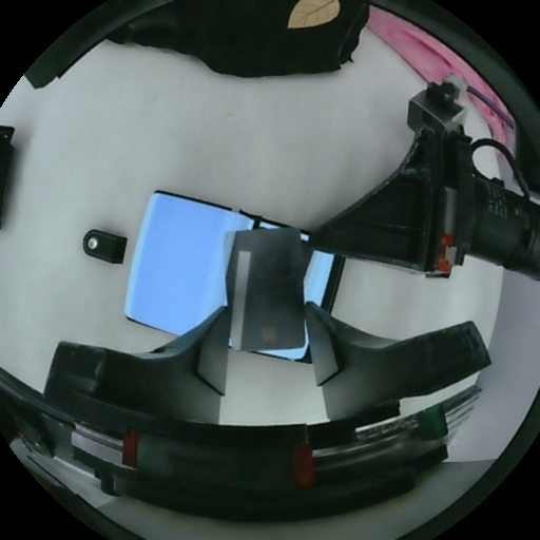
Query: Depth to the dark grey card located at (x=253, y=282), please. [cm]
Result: ~14.8 cm.
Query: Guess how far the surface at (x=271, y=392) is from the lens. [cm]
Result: ~17.3 cm.
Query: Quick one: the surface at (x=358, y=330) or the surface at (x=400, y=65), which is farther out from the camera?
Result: The surface at (x=400, y=65).
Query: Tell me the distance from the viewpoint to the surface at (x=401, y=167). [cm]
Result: ~11.0 cm.
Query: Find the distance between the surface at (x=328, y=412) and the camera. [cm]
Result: ~9.9 cm.
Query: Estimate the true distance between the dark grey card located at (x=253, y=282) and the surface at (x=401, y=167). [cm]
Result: ~12.6 cm.
